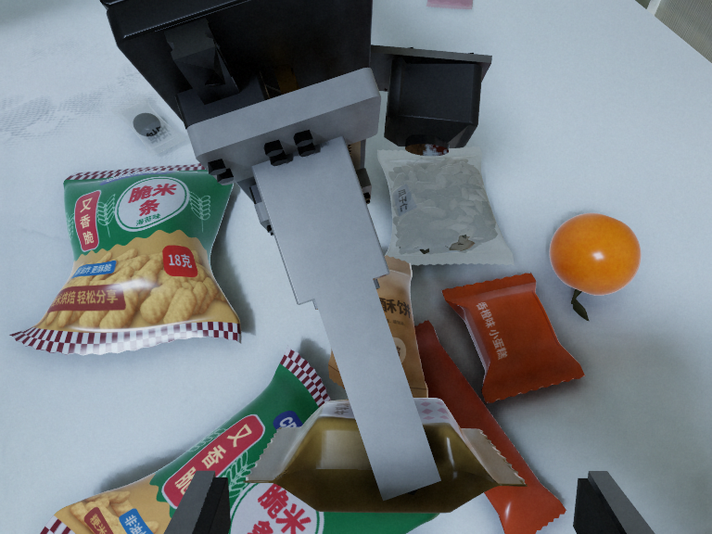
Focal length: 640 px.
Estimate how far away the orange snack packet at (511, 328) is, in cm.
34.7
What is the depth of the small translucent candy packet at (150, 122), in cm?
44.1
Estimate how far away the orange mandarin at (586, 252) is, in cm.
32.7
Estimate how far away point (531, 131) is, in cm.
43.1
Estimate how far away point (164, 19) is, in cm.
10.1
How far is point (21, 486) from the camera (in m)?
0.297
